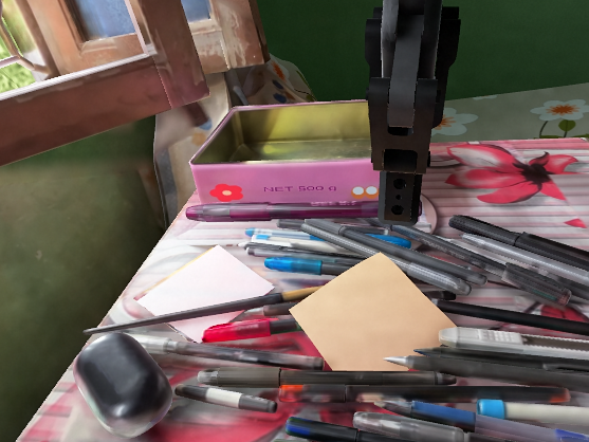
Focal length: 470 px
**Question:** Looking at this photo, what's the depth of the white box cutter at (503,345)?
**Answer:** roughly 269 millimetres

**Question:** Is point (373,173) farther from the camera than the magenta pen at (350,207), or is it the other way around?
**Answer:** point (373,173)

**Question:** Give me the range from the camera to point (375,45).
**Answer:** roughly 201 millimetres

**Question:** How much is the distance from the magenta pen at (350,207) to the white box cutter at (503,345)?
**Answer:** roughly 122 millimetres

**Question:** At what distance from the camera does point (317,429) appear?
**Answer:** roughly 242 millimetres

